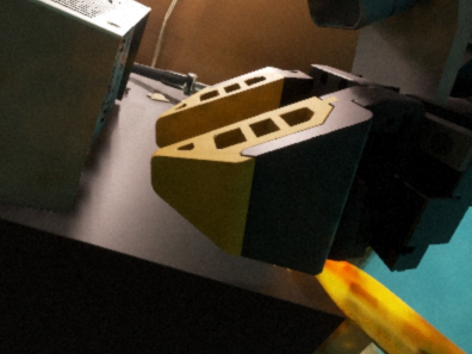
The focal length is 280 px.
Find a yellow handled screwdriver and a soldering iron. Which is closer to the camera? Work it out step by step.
Yellow handled screwdriver: at (383, 314), depth ≈ 13.5 cm
Soldering iron: at (180, 82), depth ≈ 31.9 cm
Depths: 13.5 < 31.9
Closer to the camera: yellow handled screwdriver
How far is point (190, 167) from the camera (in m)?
0.083
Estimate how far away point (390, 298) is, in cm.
14.0
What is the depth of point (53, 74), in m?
0.098
